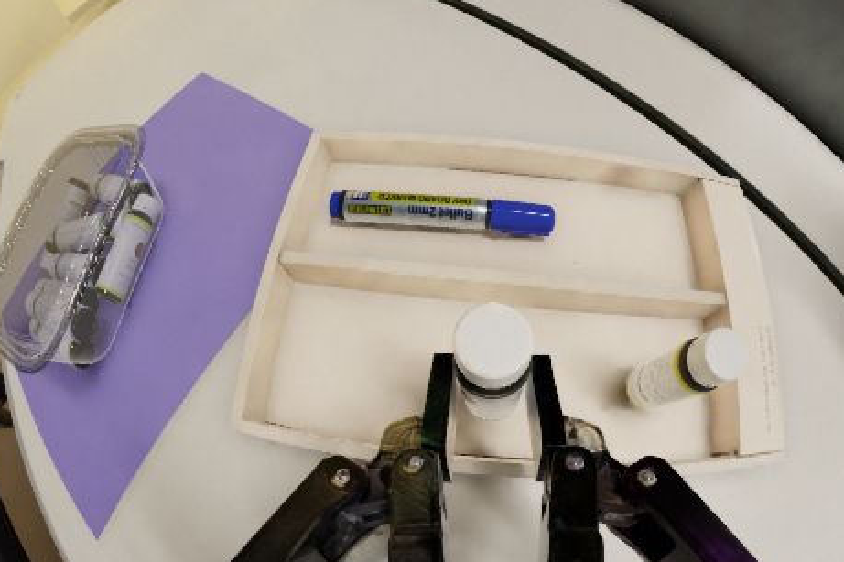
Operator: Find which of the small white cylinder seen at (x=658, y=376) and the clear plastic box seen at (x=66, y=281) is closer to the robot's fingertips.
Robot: the small white cylinder
